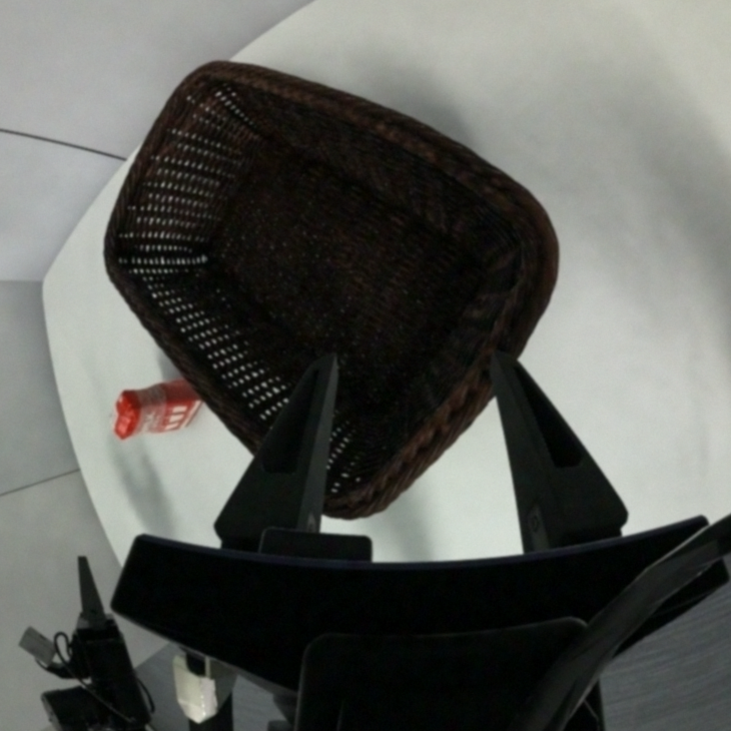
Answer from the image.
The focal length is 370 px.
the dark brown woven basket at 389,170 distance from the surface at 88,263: 50 cm
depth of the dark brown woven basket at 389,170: 19 cm
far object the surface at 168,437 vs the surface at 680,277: The surface at 168,437
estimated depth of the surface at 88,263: 43 cm
